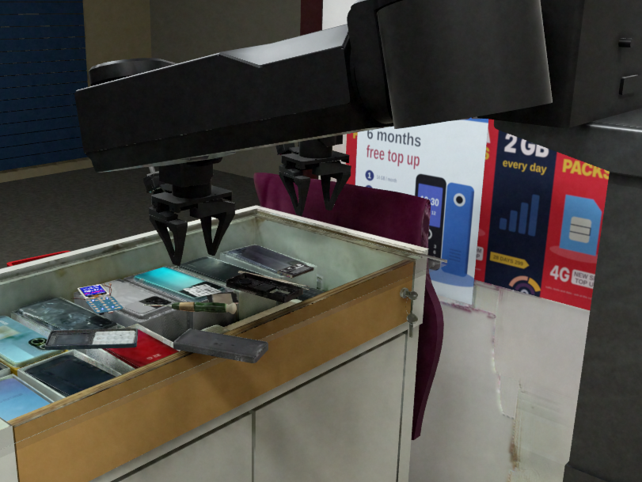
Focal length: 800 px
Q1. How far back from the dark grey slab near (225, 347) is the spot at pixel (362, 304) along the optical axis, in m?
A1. 0.31

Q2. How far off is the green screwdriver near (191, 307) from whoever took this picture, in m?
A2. 1.10

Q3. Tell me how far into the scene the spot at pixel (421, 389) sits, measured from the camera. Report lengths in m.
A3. 1.57

